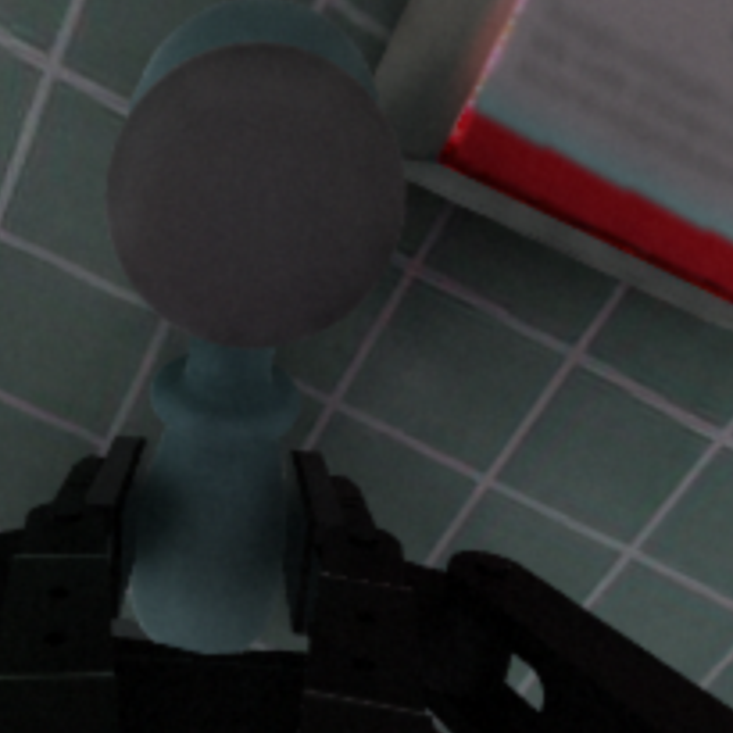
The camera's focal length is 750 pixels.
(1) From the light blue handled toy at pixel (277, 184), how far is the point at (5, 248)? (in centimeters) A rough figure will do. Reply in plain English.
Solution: Measured in 3D, the distance from the light blue handled toy at pixel (277, 184) to the point at (5, 248) is 12cm.
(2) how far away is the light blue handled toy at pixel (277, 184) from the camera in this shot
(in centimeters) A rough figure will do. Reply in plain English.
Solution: The distance from the camera to the light blue handled toy at pixel (277, 184) is 8cm.
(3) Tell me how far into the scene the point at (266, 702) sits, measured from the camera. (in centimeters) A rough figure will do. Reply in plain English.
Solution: The range from the camera to the point at (266, 702) is 8cm.
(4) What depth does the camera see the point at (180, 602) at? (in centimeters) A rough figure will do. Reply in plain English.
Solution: Relative to the camera, the point at (180, 602) sits at a depth of 14cm.
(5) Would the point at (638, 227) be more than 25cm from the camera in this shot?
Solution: no
